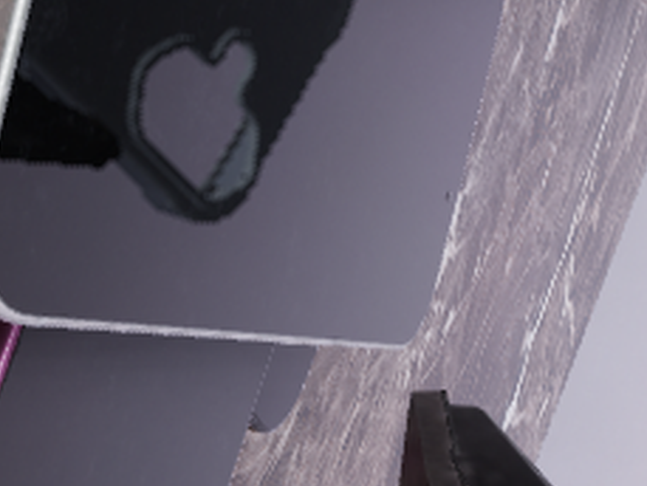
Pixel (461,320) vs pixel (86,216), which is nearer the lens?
The closer one is pixel (86,216).
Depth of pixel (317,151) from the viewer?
I'd say 0.184 m.
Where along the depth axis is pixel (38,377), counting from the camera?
I'd estimate 0.146 m.
